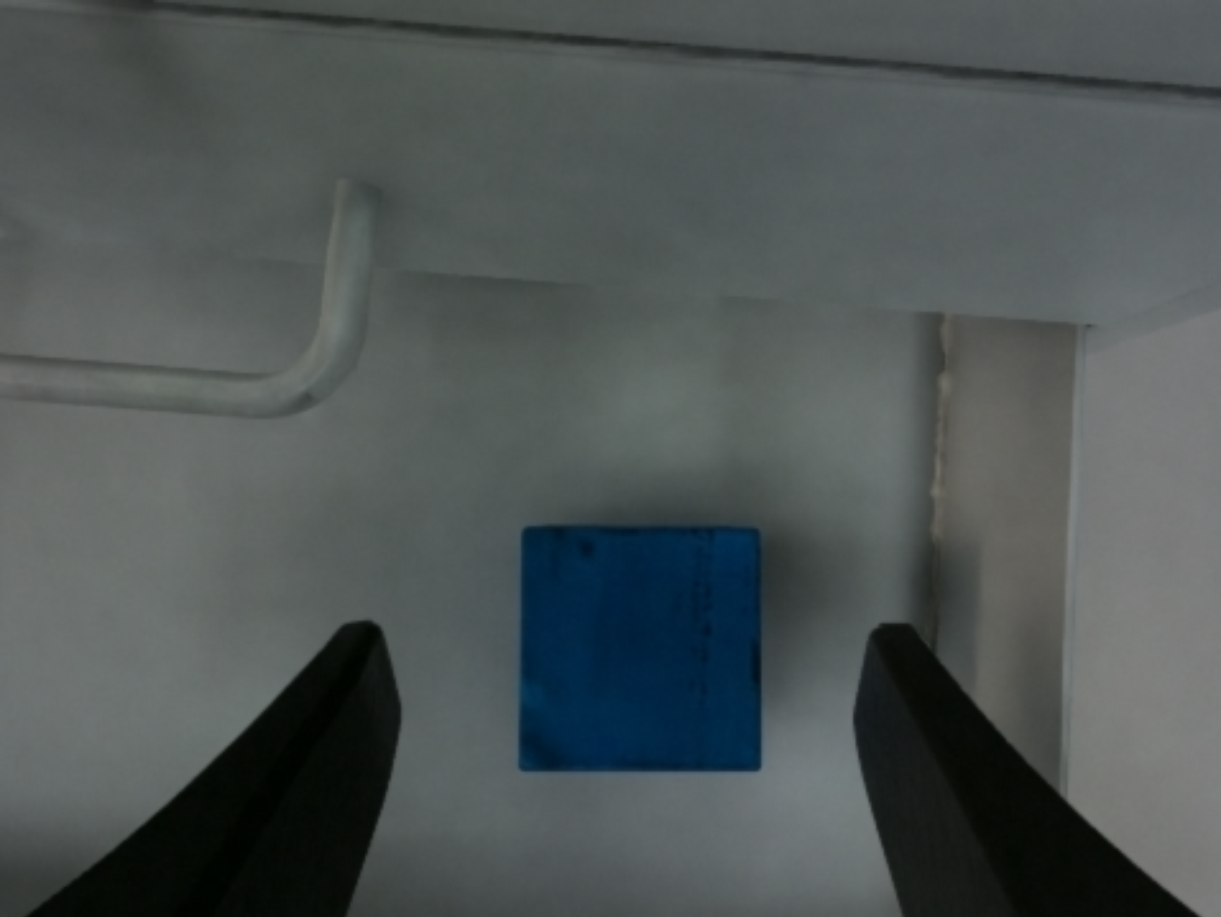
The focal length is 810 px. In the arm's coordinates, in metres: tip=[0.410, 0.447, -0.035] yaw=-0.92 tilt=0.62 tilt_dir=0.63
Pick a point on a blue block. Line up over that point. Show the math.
Blue block: pixel (634, 639)
Going straight down, the gripper lands at: (629, 631)
Offset right in the image ≈ 0.001 m
Offset up in the image ≈ -0.002 m
Image right, in the arm's axes = (cos(yaw), sin(yaw)) = (cos(-0.92), sin(-0.92)) = (0.606, -0.796)
Image up, in the arm's axes = (-sin(yaw), cos(yaw)) = (0.796, 0.606)
Move = offset right * image right + offset up * image up = 0.001 * (0.606, -0.796) + (-0.002) * (0.796, 0.606) = (-0.001, -0.002) m
New position = tip + move = (0.410, 0.447) + (-0.001, -0.002) = (0.409, 0.445) m
Distance to move = sqrt((-0.001)^2 + (-0.002)^2) = 0.002 m
Lined up before the move (within 0.02 m)? 0.002 < 0.02, so yes
